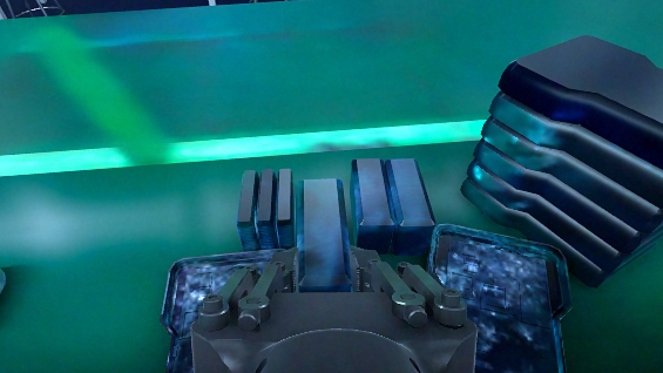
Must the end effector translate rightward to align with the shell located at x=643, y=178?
yes

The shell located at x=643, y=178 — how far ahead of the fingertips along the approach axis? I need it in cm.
around 1.9 cm

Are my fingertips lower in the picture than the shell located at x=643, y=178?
yes

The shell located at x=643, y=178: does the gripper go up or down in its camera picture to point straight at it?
up

